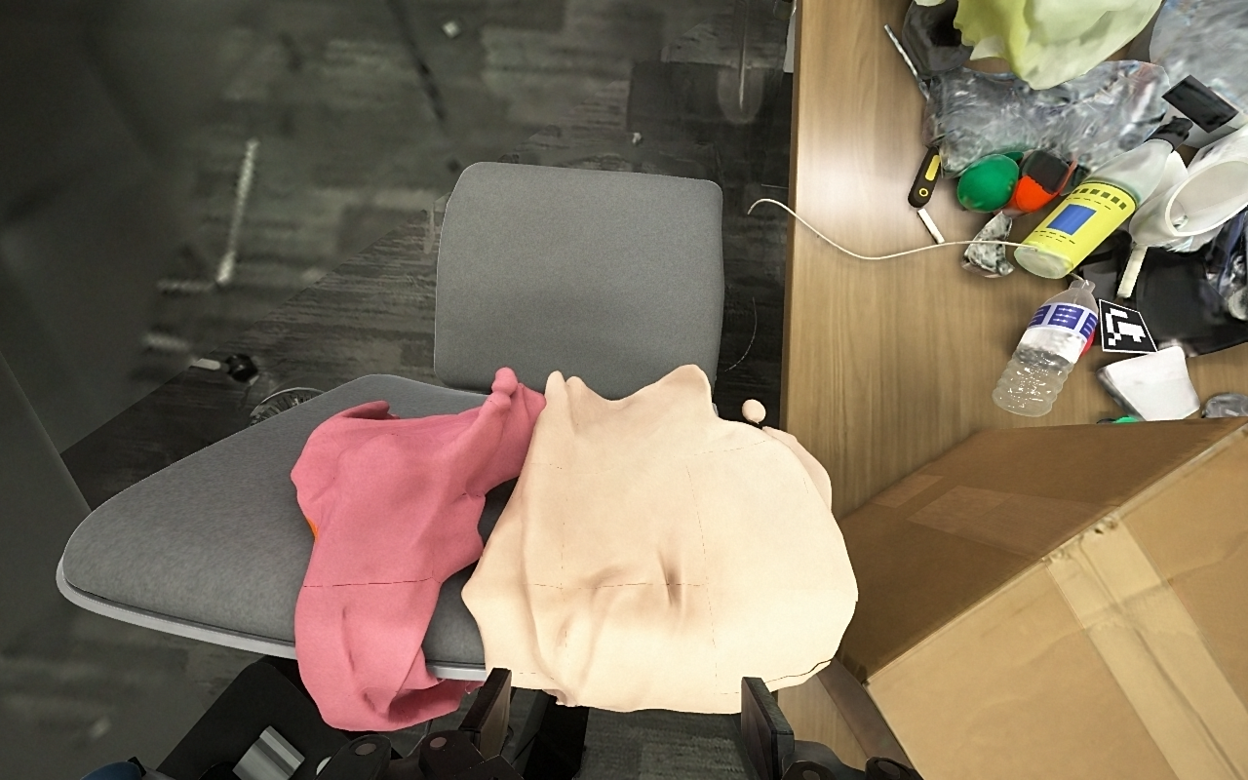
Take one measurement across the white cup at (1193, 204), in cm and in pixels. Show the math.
Real size ≈ 6.9 cm
Edge pixels: (1179, 181), (1208, 229)
Size in the image = √((1208 - 1179)² + (229 - 181)²) = 56 px
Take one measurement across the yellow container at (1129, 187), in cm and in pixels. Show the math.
Real size ≈ 6.3 cm
Edge pixels: (1105, 162), (1143, 202)
Size in the image = √((1143 - 1105)² + (202 - 162)²) = 55 px
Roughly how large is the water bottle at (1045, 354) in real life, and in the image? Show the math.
Real size ≈ 17.1 cm
Edge pixels: (1014, 413), (1081, 288)
Size in the image = √((1081 - 1014)² + (413 - 288)²) = 142 px
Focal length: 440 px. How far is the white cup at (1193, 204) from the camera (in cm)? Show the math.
Distance from the camera = focal length × real size / size in the image = 440 × 6.9 / 56 = 54.2 cm
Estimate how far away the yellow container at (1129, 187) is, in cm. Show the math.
Distance from the camera = focal length × real size / size in the image = 440 × 6.3 / 55 = 50.4 cm
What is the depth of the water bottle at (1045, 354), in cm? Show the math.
Distance from the camera = focal length × real size / size in the image = 440 × 17.1 / 142 = 53.0 cm
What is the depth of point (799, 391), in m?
0.585
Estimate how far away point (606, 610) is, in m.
0.210
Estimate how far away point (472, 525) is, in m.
0.244
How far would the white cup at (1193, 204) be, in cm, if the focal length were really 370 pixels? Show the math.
Distance from the camera = focal length × real size / size in the image = 370 × 6.9 / 56 = 45.6 cm
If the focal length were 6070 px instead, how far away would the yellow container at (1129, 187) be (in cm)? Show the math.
Distance from the camera = focal length × real size / size in the image = 6070 × 6.3 / 55 = 695.3 cm
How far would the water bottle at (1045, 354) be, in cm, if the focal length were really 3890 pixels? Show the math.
Distance from the camera = focal length × real size / size in the image = 3890 × 17.1 / 142 = 468.4 cm
